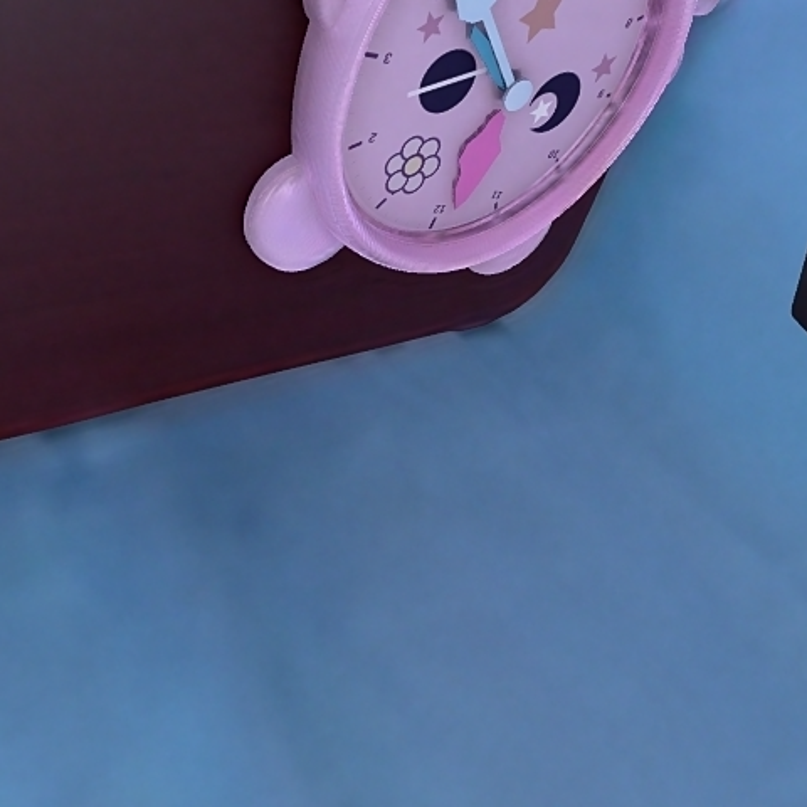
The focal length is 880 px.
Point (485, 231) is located 306 mm from the end effector's fingertips.
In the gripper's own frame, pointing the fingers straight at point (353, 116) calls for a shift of 2 mm left and 42 mm down.
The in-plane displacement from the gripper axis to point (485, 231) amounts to 55 mm right and 105 mm down.
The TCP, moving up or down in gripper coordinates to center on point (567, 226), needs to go 125 mm down.
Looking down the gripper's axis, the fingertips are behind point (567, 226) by 343 mm.
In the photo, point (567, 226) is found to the right of the gripper.
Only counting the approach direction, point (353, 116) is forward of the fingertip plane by 228 mm.
